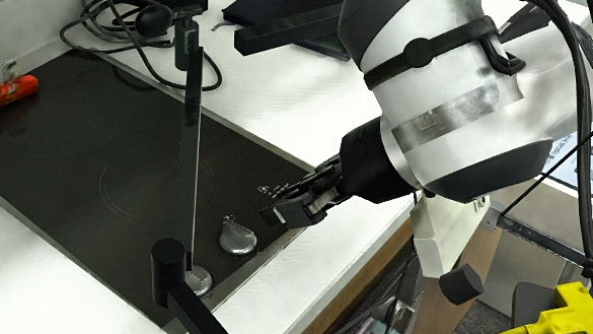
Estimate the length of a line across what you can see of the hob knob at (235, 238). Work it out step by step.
Real size: about 3.9 cm
Opposite edges: (222, 232), (253, 248)
Apparent size = sqrt((253 - 222)^2 + (248 - 232)^2) = 35 px
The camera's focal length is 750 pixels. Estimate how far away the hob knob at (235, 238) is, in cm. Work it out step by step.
Distance from the camera = focal length * real size / apparent size = 750 * 3.9 / 35 = 83.6 cm
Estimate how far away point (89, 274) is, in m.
0.808
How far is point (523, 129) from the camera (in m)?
0.501
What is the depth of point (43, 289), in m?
0.792
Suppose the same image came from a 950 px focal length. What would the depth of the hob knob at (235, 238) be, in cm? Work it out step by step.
Distance from the camera = focal length * real size / apparent size = 950 * 3.9 / 35 = 105.9 cm
